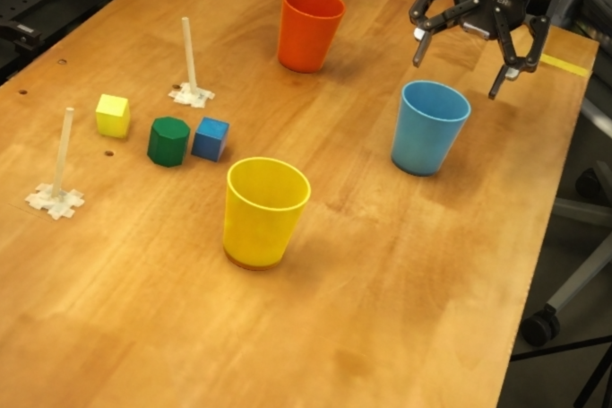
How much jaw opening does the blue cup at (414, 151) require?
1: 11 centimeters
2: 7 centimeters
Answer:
2: 7 centimeters
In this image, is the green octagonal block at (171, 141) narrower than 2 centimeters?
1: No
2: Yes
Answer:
1: No
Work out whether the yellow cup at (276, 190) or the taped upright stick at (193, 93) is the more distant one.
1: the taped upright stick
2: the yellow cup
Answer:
1: the taped upright stick
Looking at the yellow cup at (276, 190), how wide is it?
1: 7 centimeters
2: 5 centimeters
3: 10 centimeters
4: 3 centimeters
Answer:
1: 7 centimeters
